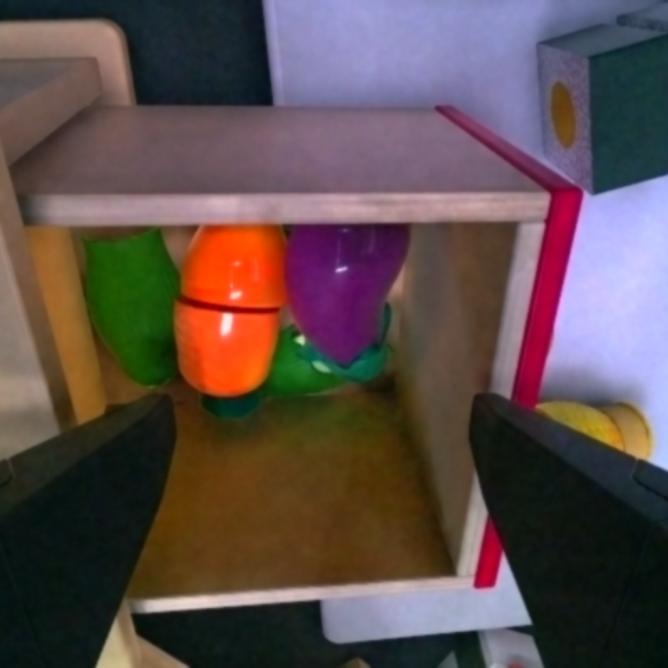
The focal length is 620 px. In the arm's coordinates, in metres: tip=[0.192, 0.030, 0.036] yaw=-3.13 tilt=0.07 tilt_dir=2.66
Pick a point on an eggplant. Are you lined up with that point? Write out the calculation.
Eggplant: at (358, 273)
Spot straight below the gripper: (308, 277)
Gap right in the picture: about 0.013 m
Gap up in the picture: about 0.002 m
Picture right, in the arm's axes = (cos(yaw), sin(yaw)) = (cos(-3.13), sin(-3.13)) = (-1.000, -0.012)
Picture up, in the arm's axes = (-sin(yaw), cos(yaw)) = (0.012, -1.000)
Move = gap right * picture right + gap up * picture up = 0.013 * (-1.000, -0.012) + 0.002 * (0.012, -1.000) = (-0.013, -0.002) m
New position = tip + move = (0.192, 0.030) + (-0.013, -0.002) = (0.179, 0.028) m
Length of the move = sqrt((-0.013)^2 + (-0.002)^2) = 0.013 m
Lined up (within 0.02 m)? 0.013 < 0.02, so yes
